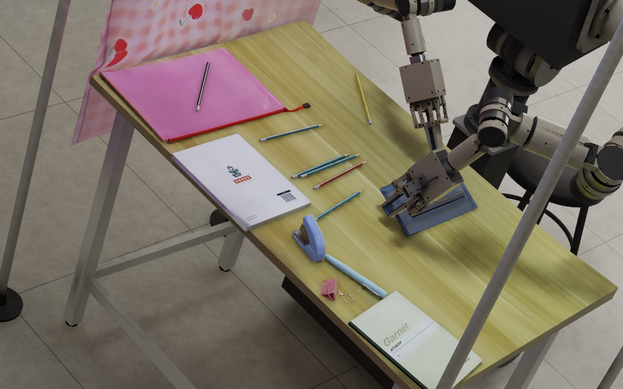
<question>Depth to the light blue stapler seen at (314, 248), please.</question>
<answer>Looks like 2.85 meters.</answer>
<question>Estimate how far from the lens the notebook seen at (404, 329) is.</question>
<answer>It's roughly 2.78 meters from the lens.</answer>
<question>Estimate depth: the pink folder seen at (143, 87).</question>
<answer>About 3.13 meters.</answer>
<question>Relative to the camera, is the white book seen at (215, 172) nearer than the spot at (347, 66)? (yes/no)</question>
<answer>yes</answer>
